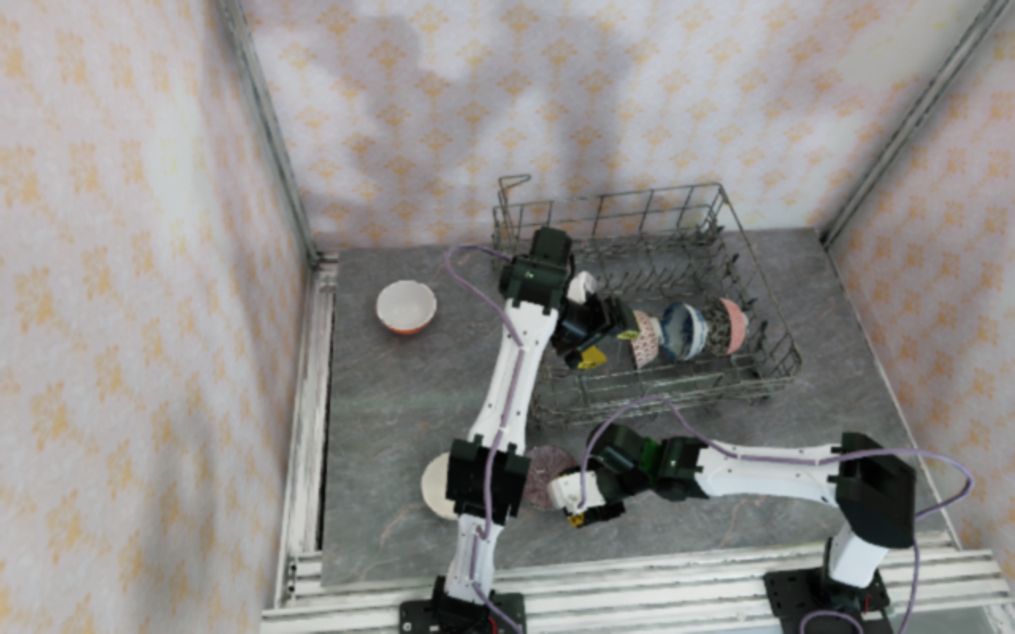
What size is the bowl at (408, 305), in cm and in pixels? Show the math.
Actual span ≈ 11.8 cm
Opposite edges: (376, 306), (436, 306)
Span in the image = 436 − 376 = 60 px
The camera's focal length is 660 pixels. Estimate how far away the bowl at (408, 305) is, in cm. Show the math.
Depth = focal length × actual span ÷ span in the image = 660 × 11.8 ÷ 60 = 129.8 cm
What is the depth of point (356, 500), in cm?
114.8
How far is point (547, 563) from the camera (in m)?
1.11
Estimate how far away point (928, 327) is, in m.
1.28
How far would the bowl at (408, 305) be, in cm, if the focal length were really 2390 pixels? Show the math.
Depth = focal length × actual span ÷ span in the image = 2390 × 11.8 ÷ 60 = 470.0 cm
